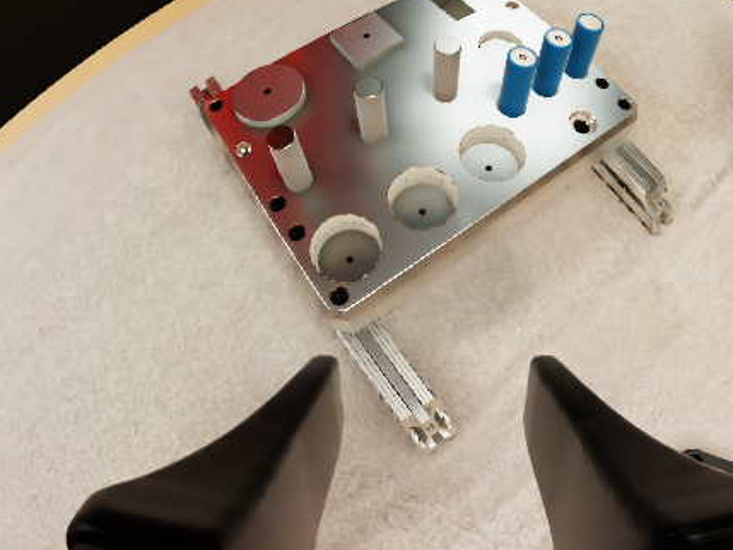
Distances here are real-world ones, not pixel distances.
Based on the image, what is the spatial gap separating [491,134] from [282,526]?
0.28m

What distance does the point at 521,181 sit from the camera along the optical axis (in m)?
0.28

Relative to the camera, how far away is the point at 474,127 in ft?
0.95

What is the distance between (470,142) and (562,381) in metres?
0.24

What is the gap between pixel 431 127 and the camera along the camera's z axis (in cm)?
29.3

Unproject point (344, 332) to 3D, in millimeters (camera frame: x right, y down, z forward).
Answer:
(-13, 34, 297)

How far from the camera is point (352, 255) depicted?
29.2 centimetres

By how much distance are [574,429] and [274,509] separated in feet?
0.17

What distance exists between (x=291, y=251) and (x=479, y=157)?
0.431ft

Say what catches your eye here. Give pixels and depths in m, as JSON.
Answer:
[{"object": "silver round metal block", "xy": [270, 84], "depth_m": 0.311}, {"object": "silver metal plate", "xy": [431, 117], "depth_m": 0.296}]

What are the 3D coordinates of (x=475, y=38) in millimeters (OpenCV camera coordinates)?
(74, -165, 315)

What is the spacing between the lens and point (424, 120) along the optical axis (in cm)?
29.6

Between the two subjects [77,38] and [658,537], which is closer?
[658,537]

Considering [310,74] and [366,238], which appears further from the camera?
[310,74]

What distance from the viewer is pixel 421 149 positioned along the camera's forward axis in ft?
0.95

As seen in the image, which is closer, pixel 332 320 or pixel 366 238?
pixel 332 320

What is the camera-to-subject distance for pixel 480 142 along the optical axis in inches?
12.10

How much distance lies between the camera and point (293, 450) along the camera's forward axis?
0.265ft
